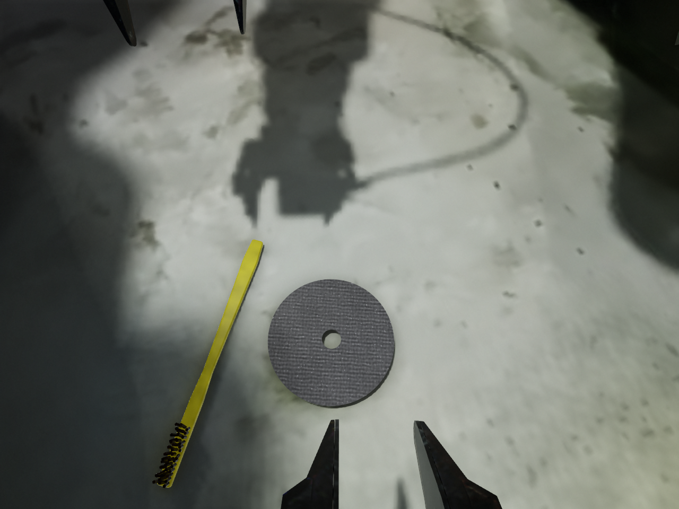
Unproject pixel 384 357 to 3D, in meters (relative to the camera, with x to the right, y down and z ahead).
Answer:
(0.037, 0.085, 0.351)

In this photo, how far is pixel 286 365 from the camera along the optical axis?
0.34m

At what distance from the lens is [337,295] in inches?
14.53

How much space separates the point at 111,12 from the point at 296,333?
0.809 feet

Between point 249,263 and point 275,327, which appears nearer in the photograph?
point 275,327

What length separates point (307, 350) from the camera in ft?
1.15

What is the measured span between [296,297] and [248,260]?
5.6cm

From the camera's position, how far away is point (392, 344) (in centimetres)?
35.6

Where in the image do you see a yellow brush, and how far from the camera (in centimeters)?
[256, 249], 38.4 centimeters

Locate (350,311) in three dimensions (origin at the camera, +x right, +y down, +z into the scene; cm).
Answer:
(0.9, 4.9, 36.4)

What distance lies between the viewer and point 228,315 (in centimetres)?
36.0

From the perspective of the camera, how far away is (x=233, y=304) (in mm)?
364

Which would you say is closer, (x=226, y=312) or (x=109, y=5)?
(x=109, y=5)

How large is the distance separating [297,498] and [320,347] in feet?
0.85

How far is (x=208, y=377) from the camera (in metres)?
0.34

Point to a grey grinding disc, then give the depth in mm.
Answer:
(319, 299), 367 mm

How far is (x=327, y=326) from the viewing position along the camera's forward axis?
0.36m

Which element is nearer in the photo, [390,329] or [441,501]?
[441,501]
